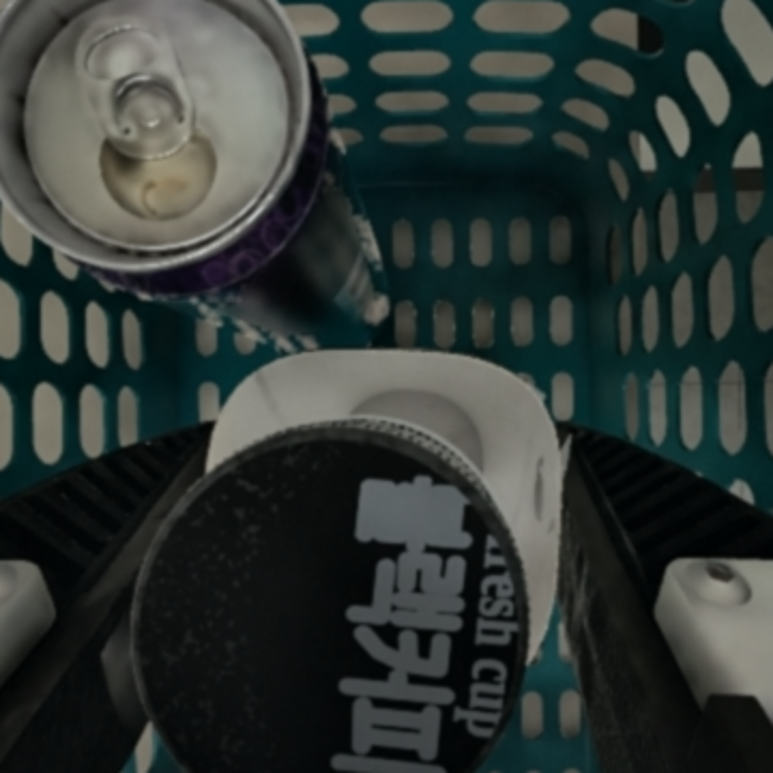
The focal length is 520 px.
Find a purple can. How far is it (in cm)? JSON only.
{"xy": [91, 121], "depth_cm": 8.6}
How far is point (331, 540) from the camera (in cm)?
4.9
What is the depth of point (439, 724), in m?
0.048
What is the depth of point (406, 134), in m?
0.241
